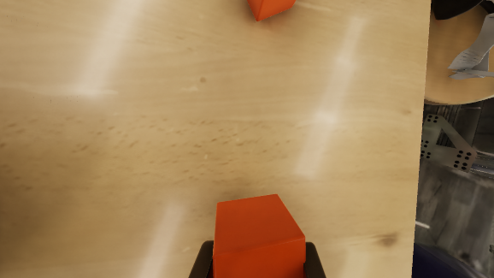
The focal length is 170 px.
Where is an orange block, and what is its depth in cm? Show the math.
Pixel: (272, 259)
Opposite edges: (212, 257), (305, 257)
Size in the image = 305 - 212 = 93 px
Real size ≈ 3.3 cm
Depth = focal length * real size / size in the image = 170 * 3.3 / 93 = 6.0 cm
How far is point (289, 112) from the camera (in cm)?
11.6
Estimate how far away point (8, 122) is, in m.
0.087
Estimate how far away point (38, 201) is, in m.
0.090
